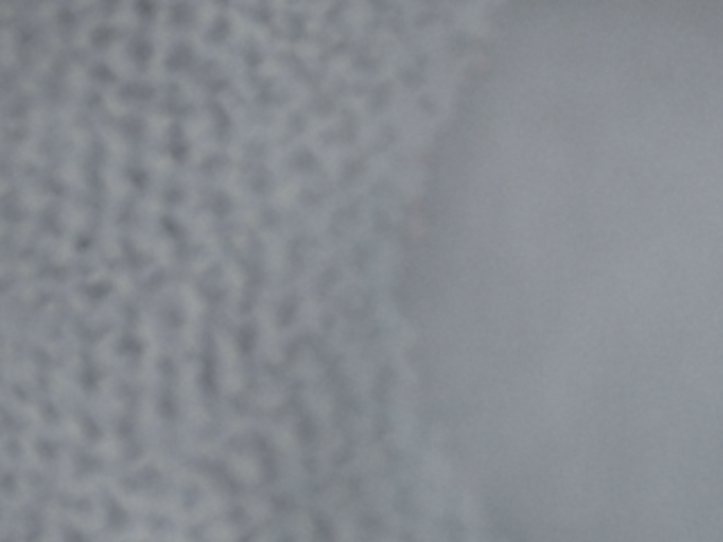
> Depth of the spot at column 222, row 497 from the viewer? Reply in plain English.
As far as I can tell, the spot at column 222, row 497 is 17.1cm from the camera.
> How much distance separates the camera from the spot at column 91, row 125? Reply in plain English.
Seen from the camera, the spot at column 91, row 125 lies at a depth of 18.1cm.
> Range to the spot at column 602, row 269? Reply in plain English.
The spot at column 602, row 269 appears at a camera distance of 17.5cm.
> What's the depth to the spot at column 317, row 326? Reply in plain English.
The z-distance from the camera to the spot at column 317, row 326 is 17.5cm.
